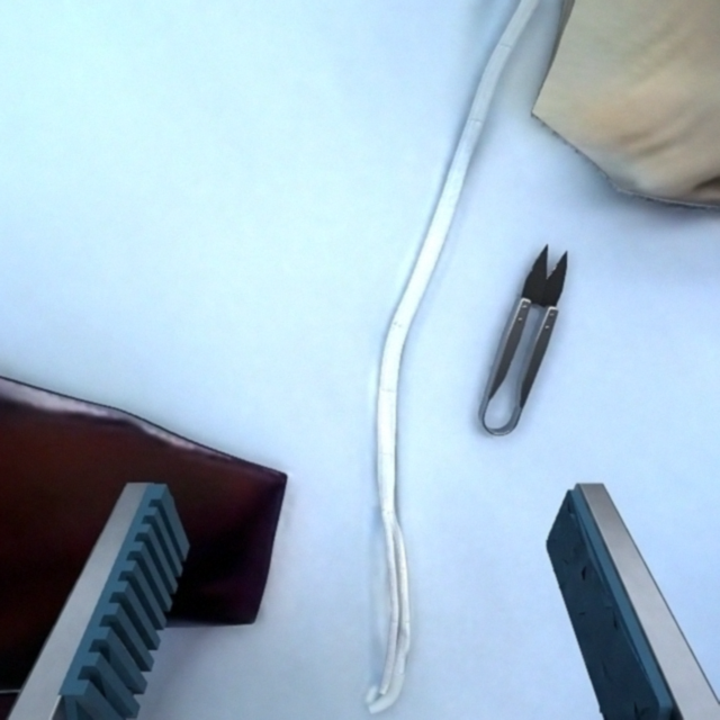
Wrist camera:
Query: How far back from the lens is the small thread clippers located at (538, 278)? Use cm. A rough figure will do.
Result: 26
Query: Quick check: how far is the white cord located at (385, 420) from the small thread clippers located at (538, 278)? Use cm. A rough figure will do.
Result: 11
Query: How far is pixel (395, 419) to pixel (690, 19)? Use cm. A rough figure will do.
Result: 22
